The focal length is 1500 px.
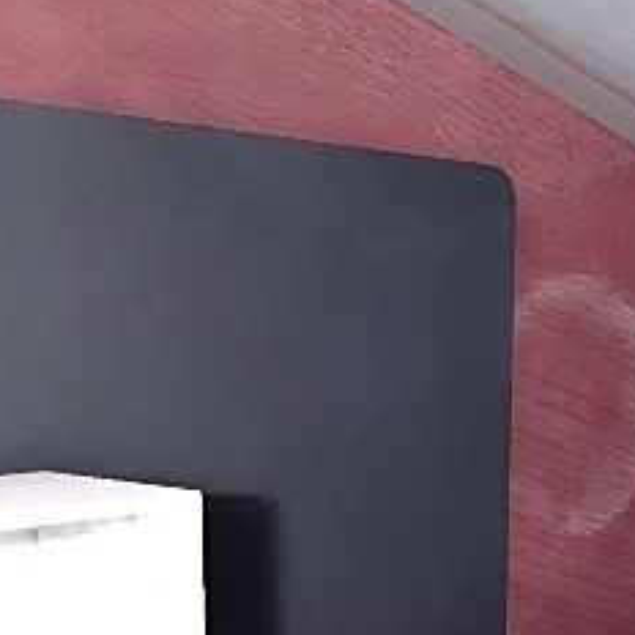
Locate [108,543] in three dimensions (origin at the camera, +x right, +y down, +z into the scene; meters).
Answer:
(-0.043, 0.046, 0.307)

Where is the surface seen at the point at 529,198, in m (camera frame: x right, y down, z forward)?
(0.061, -0.034, 0.433)

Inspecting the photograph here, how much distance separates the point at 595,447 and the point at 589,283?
0.049 meters

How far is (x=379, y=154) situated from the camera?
0.395 m

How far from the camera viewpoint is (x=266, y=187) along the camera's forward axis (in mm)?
372

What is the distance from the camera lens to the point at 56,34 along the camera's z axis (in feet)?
1.110

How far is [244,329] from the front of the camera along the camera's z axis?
0.368 meters

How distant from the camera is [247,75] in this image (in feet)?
1.219

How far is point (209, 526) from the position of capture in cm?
36.1

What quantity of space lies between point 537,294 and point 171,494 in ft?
0.599

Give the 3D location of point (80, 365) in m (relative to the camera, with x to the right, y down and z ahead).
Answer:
(-0.054, 0.011, 0.339)

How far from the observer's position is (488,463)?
419 millimetres

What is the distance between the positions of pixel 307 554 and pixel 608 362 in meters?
0.125

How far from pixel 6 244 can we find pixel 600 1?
196mm

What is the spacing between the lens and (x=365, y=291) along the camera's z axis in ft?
1.286

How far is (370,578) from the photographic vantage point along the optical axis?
0.393 meters
